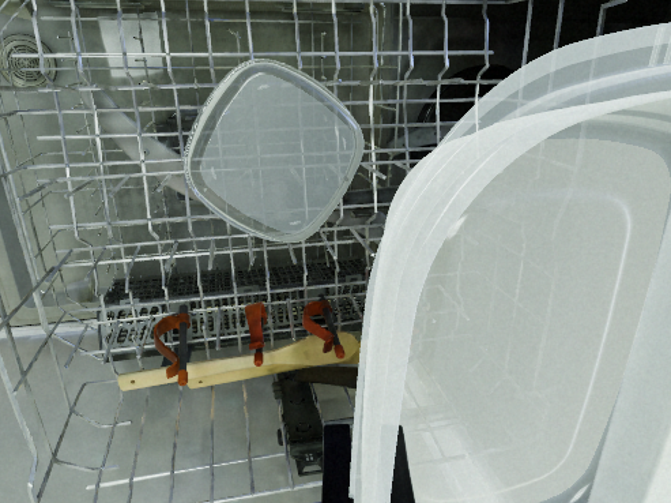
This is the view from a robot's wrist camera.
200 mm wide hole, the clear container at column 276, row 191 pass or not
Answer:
yes
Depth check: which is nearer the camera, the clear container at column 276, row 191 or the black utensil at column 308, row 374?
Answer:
clear container
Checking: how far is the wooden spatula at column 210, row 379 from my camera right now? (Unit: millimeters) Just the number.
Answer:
628
